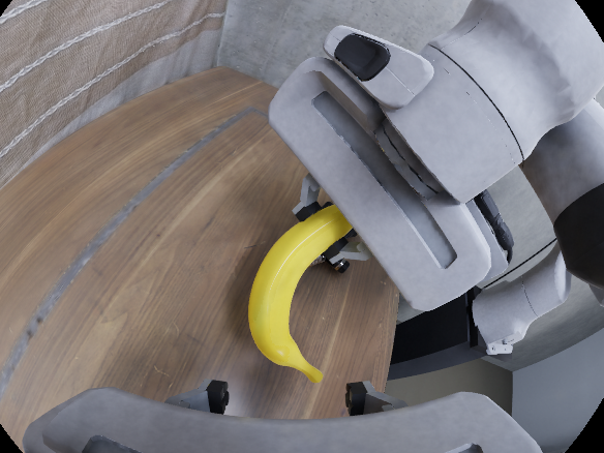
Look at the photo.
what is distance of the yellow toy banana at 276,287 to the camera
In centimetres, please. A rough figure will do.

18 cm

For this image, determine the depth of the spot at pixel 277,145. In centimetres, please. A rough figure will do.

54 cm

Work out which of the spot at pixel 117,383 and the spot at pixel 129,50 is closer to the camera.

the spot at pixel 117,383

